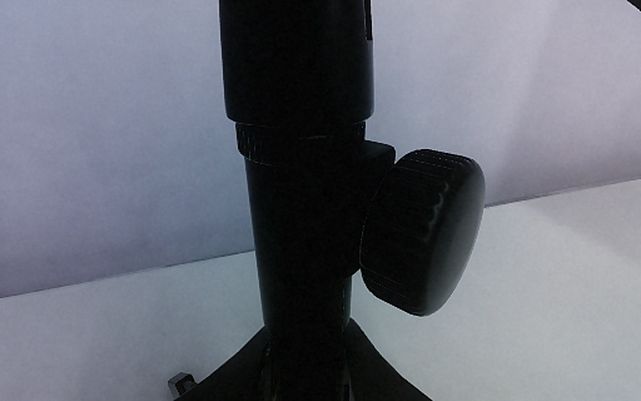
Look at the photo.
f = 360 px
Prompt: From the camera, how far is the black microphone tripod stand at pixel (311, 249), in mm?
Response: 56 millimetres.

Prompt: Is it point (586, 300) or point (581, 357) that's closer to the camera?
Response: Point (581, 357).

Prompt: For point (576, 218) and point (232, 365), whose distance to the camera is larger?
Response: Point (576, 218).

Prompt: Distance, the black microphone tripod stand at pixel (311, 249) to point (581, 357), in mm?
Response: 236 millimetres.

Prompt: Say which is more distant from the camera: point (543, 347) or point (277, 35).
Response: Point (543, 347).

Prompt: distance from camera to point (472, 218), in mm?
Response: 46 millimetres.

